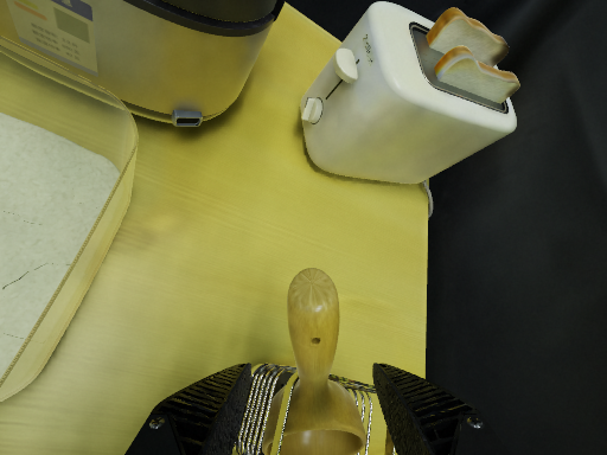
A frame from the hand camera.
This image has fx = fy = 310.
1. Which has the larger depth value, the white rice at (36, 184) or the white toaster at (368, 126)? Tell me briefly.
The white toaster is farther.
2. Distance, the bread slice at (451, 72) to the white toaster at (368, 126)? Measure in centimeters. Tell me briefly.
Straight line: 9.8 cm.
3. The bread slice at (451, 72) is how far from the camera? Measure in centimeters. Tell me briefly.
Depth: 32.1 cm.
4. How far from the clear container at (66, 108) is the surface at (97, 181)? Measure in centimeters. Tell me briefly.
About 6.0 cm.
